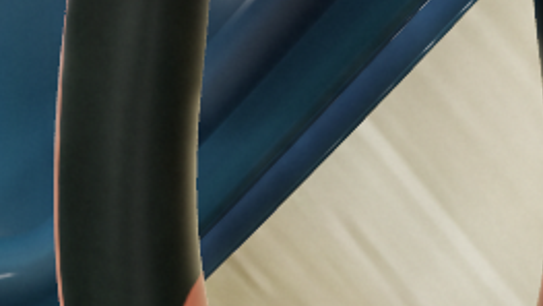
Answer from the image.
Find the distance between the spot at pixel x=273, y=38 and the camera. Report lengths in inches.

6.9 inches.

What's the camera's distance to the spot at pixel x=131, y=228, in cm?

6.9 centimeters.

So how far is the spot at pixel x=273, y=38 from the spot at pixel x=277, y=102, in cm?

3.2 centimeters.

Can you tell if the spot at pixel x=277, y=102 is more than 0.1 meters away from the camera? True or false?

True.

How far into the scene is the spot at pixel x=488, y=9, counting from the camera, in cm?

17.5 centimeters.

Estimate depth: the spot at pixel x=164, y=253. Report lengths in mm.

71 millimeters.

